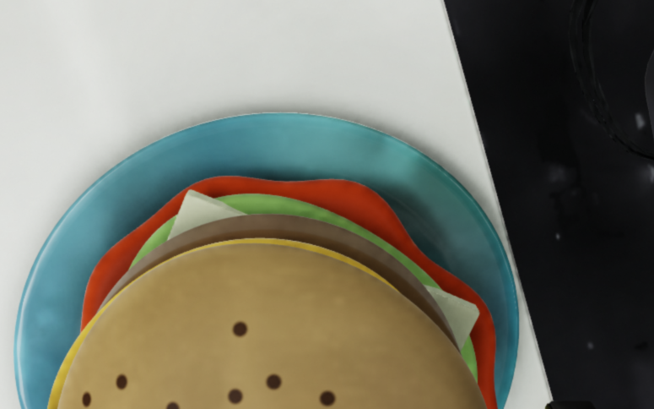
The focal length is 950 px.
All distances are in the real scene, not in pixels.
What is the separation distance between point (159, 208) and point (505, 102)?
2.644 ft

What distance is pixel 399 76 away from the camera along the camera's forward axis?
188mm

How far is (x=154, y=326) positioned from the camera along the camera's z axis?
0.440ft

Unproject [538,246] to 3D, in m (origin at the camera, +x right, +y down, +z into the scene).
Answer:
(0.219, 0.043, 0.986)

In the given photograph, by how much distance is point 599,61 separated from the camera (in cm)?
94.8

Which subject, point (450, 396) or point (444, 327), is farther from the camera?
point (444, 327)

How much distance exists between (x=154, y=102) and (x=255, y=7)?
0.090ft

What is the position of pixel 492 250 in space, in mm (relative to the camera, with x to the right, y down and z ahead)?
(33, 9, 189)

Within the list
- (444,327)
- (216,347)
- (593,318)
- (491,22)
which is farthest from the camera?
(593,318)

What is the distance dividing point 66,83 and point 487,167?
0.085 m

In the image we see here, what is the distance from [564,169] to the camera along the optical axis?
3.182ft

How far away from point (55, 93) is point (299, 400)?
3.56 inches

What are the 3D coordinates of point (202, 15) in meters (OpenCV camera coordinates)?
(-0.024, -0.037, 0.185)

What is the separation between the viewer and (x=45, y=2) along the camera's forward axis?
0.184 meters

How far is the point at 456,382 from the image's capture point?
0.448 feet

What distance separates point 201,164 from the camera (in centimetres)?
18.1

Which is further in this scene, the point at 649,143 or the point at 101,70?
the point at 649,143

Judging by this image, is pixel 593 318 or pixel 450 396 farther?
pixel 593 318

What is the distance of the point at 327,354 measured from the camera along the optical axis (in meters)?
0.131

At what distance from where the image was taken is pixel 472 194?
193mm

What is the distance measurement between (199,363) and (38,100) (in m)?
0.081

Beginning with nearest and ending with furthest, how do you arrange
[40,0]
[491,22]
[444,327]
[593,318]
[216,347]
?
[216,347] → [444,327] → [40,0] → [491,22] → [593,318]

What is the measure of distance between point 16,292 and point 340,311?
0.091 m
